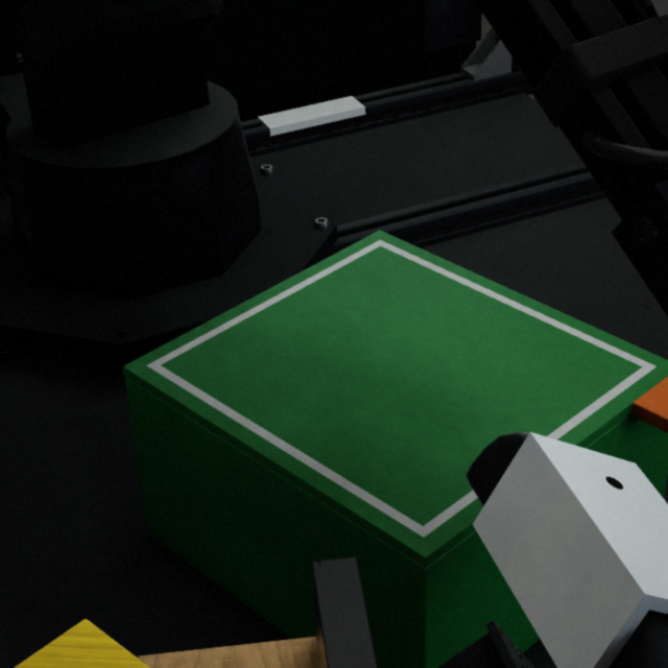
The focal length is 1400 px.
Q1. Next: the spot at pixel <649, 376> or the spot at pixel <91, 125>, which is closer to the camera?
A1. The spot at pixel <649, 376>.

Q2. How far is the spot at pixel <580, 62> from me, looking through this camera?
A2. Approx. 15.6 in.

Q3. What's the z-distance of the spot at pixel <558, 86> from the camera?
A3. Approx. 16.0 in.

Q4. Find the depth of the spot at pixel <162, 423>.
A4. Approx. 22.0 in.

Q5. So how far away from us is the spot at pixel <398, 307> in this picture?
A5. Approx. 23.3 in.

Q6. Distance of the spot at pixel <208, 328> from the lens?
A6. Approx. 23.0 in.

